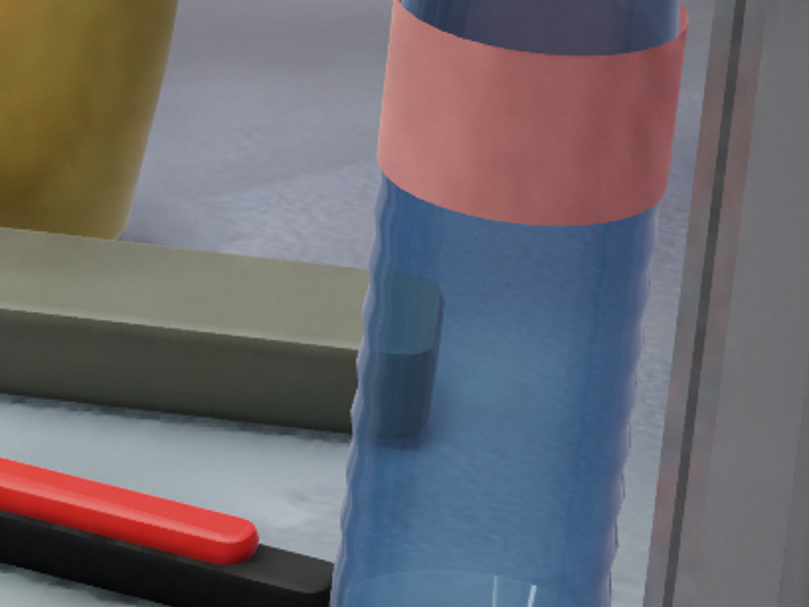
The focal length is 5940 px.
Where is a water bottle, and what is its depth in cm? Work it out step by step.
Location: (475, 491)
Edges: (364, 333), (638, 363)
Size in the image = √((638 - 364)² + (363 - 333)²) = 276 px
Real size ≈ 5.8 cm
Depth = focal length · real size / size in the image = 5940 · 5.8 / 276 = 124.8 cm
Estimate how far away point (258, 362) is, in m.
1.39
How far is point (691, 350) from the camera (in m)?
1.12
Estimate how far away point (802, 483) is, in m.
1.11
